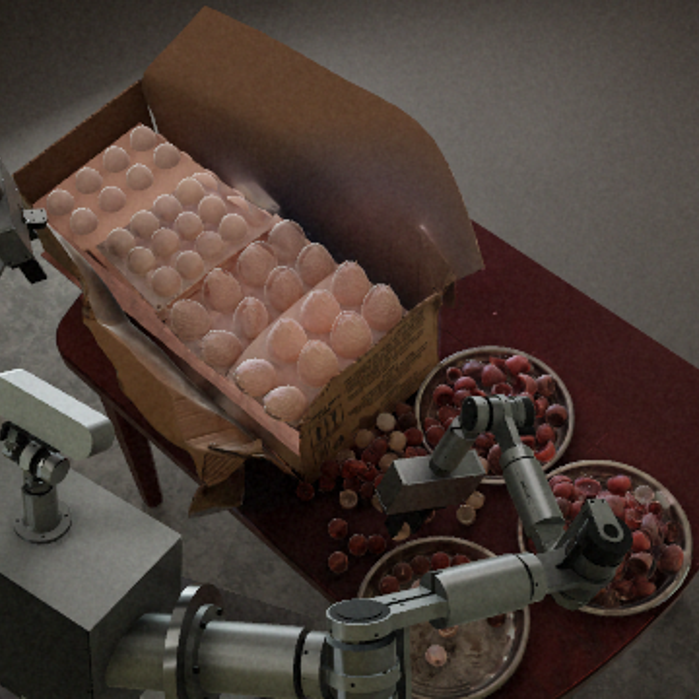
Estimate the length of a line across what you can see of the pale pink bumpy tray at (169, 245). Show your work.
Actual span: about 23.5 cm
Edges: (126, 278), (230, 200)
Apparent span = sqrt((230 - 126)^2 + (278 - 200)^2) = 130 px
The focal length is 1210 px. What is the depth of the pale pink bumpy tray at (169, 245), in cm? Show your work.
Depth = focal length * actual span / apparent span = 1210 * 23.5 / 130 = 218.7 cm
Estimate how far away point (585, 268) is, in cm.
309.7
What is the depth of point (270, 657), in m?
1.363
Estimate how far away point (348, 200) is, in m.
2.070
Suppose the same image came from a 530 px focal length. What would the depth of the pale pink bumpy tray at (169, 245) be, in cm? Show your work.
Depth = focal length * actual span / apparent span = 530 * 23.5 / 130 = 95.8 cm
